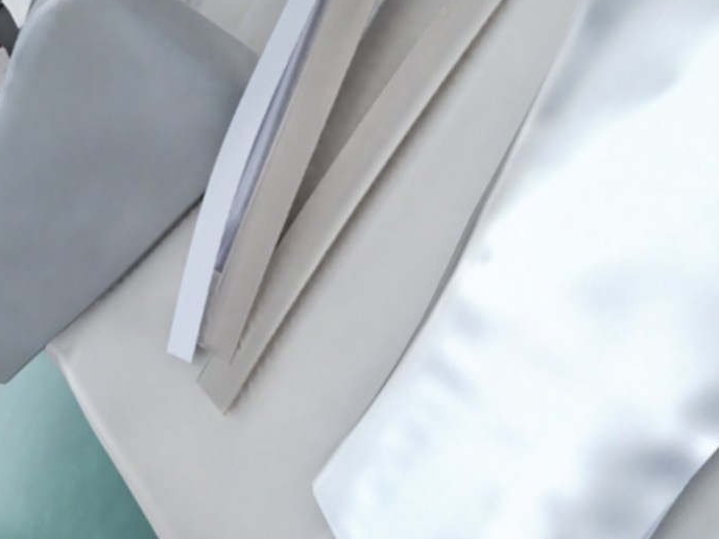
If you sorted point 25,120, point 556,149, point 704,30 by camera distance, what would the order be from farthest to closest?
point 25,120 > point 556,149 > point 704,30

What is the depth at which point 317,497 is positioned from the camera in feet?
0.56

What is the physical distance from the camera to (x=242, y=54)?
1.017 feet

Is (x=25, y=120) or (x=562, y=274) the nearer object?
(x=562, y=274)

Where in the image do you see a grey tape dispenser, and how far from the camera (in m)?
(111, 185), 0.290 m

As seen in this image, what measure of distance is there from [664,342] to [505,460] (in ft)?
0.12

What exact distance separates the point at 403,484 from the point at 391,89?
0.14 metres

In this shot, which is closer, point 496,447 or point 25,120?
point 496,447

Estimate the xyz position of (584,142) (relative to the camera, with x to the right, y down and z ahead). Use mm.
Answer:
(43, -25, 136)

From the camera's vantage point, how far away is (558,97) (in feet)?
0.47

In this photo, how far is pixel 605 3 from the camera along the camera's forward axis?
0.14 m

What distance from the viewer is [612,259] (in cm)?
12.8

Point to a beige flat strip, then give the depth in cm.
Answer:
(310, 222), 23.3 cm

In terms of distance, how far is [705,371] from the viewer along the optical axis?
113 millimetres

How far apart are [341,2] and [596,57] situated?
132 mm

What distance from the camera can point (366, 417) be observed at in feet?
0.56

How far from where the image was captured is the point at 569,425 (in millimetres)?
126

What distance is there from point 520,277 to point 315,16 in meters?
0.16

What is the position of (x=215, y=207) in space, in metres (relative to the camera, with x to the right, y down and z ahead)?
(-0.055, -0.023, 0.253)
